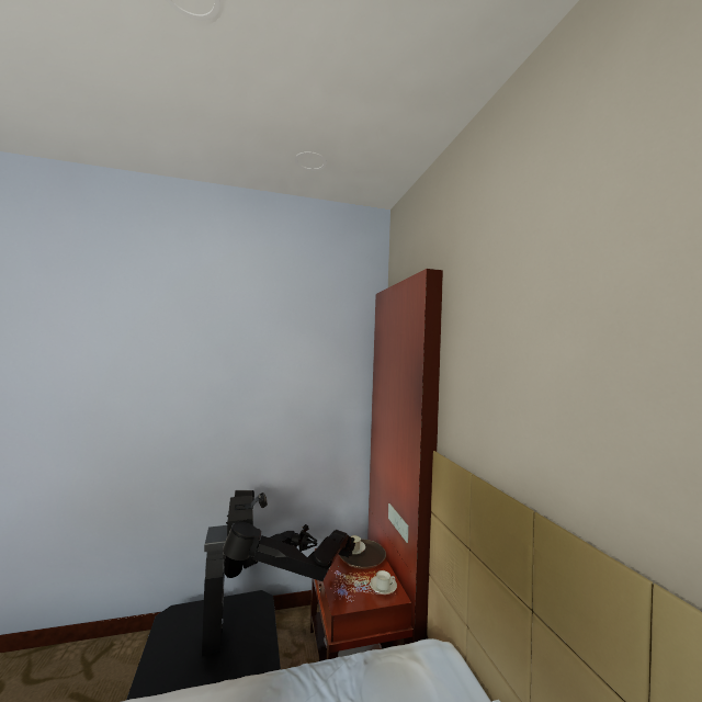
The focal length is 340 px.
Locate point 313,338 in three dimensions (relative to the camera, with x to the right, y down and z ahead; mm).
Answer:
(-251, -84, 2225)

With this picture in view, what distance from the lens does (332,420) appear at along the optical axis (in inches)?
88.98

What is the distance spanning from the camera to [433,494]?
1.59 m

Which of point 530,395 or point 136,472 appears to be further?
point 136,472

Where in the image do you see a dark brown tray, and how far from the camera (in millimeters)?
[373,557], 1938 millimeters

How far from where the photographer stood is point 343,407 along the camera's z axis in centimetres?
227.9

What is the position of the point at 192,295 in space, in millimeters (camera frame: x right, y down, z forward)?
(-965, -337, 2040)

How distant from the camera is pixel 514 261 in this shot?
115.5 cm

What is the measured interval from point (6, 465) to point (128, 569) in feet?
2.89

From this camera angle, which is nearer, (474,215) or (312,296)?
(474,215)

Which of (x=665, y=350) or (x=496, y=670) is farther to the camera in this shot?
(x=496, y=670)

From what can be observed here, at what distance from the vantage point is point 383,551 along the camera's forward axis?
198.5 cm

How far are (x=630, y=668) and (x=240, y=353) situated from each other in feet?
6.61

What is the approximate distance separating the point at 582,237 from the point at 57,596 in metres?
2.97

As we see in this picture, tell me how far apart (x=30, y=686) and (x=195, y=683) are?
37.72 inches

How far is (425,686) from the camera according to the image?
117.0 centimetres

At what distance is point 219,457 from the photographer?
208.0 centimetres

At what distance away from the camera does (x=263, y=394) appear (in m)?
2.15
